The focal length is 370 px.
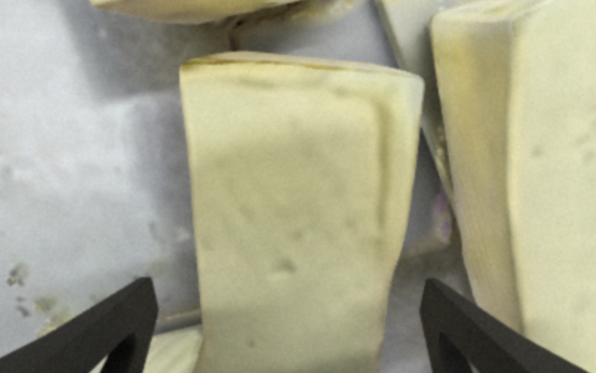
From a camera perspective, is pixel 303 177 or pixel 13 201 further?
pixel 13 201

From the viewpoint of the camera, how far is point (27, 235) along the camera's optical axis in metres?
0.165

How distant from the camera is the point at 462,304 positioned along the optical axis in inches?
3.45

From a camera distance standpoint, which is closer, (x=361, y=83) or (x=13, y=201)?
(x=361, y=83)

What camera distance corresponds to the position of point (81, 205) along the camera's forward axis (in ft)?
0.531

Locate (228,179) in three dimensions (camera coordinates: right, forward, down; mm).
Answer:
(-19, 102, -2)

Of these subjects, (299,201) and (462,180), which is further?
(462,180)

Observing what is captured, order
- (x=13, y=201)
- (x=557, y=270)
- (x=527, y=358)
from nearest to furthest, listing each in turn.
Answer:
(x=527, y=358) < (x=557, y=270) < (x=13, y=201)

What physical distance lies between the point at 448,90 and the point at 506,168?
0.050 m

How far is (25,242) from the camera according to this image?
16.6cm

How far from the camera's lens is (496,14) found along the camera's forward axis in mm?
75

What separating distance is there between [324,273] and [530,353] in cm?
5.6

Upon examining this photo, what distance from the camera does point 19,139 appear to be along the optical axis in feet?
0.502

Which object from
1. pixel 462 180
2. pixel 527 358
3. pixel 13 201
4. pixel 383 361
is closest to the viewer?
pixel 527 358

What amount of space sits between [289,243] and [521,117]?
67 mm

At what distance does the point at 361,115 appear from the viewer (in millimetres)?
94

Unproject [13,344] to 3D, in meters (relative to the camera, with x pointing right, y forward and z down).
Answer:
(-0.137, 0.182, 0.076)

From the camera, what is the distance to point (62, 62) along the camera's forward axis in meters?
0.144

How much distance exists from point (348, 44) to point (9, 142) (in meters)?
0.144

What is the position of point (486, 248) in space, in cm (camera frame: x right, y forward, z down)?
(5.9, 11.3, 1.9)

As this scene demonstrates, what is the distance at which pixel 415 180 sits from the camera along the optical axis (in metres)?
0.161

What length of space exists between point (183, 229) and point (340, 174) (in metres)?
0.094
